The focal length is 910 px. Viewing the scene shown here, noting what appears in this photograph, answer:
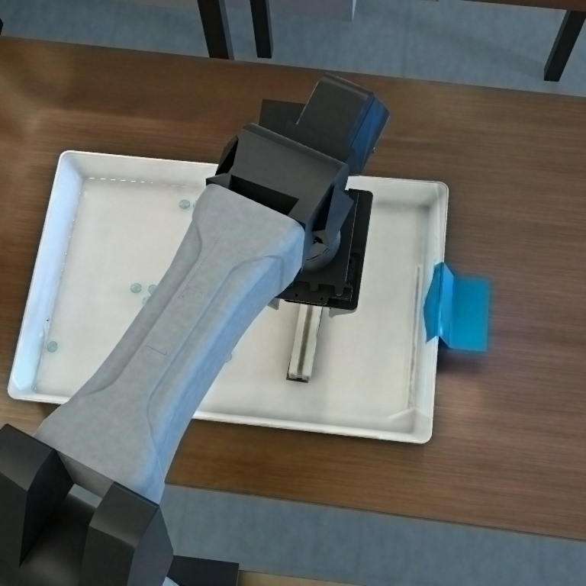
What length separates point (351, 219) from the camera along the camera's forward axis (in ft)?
2.35

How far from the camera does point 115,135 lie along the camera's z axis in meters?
0.95

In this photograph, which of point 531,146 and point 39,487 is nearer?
point 39,487

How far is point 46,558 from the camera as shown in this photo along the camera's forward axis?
48.0 centimetres

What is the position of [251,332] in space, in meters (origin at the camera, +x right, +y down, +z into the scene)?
(-0.040, 0.037, 0.865)

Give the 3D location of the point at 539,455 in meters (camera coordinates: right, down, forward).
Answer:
(0.222, 0.147, 0.818)

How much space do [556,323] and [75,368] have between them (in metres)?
0.46

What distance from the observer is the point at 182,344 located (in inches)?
18.91

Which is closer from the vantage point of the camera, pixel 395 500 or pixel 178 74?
pixel 395 500

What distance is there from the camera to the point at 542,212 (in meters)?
0.90

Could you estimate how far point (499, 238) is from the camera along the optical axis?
890mm

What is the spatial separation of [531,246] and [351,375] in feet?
0.72

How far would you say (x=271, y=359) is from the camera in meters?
0.85

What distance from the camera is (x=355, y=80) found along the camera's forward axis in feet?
3.14

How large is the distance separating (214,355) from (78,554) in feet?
0.42

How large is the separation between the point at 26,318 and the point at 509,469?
0.46 metres

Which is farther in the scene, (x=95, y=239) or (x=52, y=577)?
(x=95, y=239)
